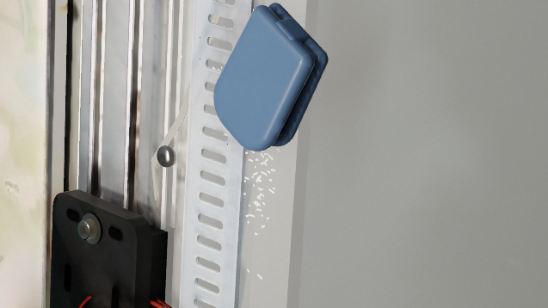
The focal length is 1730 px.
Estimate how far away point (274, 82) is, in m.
0.78
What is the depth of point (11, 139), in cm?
96.9
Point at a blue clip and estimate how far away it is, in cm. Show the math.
Location: (279, 77)
Opposite edges: (238, 142), (298, 23)
Size in the image = √((298 − 238)² + (142 − 23)²) = 133 px
Real size ≈ 6.3 cm
Distance from the camera = focal length × real size ÷ size in the image = 1730 × 6.3 ÷ 133 = 81.9 cm
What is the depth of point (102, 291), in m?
0.89
